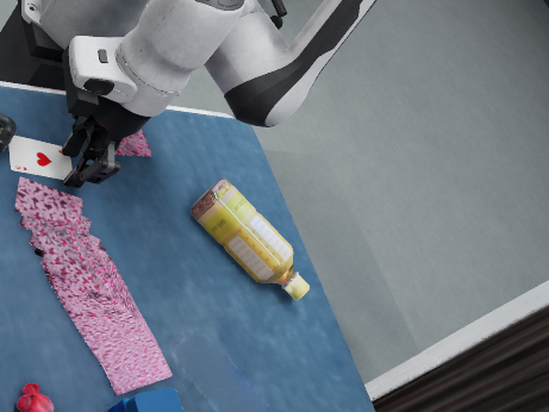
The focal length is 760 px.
Input: From this vantage point, how far off is the playing card at (26,158)? Give it in centimeters. Just the number.
Output: 95.8
Input: How far does the point at (301,260) lie from the point of view of this shot? Give it in centimeters. Just the number.
Output: 121.2
Input: When you look at this photo, can you tell me which of the two, the point at (253,36) or the point at (214,120), is positioned farther away from the camera that took it?
Output: point at (214,120)
Input: I'm wondering how far the point at (73,189) is from the point at (250,142). Give it in centimeters. Just the number.
Output: 39.5
Input: Which is at less depth: the point at (250,142) or the yellow tea bottle at (267,268)?
Output: yellow tea bottle at (267,268)
Input: I need the actual distance from the playing card at (26,158) to the yellow tea bottle at (267,268), not the on-screen one. Give it in centimeters. Just the number.
Output: 36.2
Input: What's the distance between the point at (214,120) and the point at (291,93)? Give it in centimeters. Just the number.
Output: 42.5
Input: Which is nearer in depth, the point at (276,258) or the point at (291,93)?
Output: point at (291,93)
